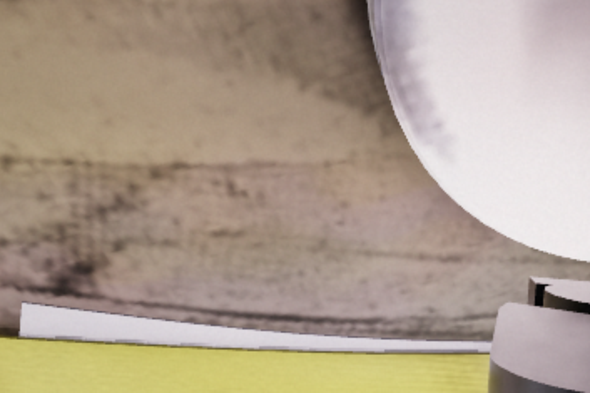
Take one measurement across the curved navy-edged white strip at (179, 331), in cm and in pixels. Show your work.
Actual size ≈ 10.3 cm
Opposite edges: (20, 318), (416, 352)
Size in the image = √((416 − 20)² + (352 − 318)²) = 397 px
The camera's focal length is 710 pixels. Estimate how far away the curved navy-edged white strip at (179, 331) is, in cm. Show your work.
Distance from the camera = focal length × actual size ÷ size in the image = 710 × 10.3 ÷ 397 = 18.4 cm
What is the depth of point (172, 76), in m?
0.142
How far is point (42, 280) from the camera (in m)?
0.170
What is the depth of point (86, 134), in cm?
14.8
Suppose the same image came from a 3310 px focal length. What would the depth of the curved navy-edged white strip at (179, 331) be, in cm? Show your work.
Distance from the camera = focal length × actual size ÷ size in the image = 3310 × 10.3 ÷ 397 = 85.9 cm
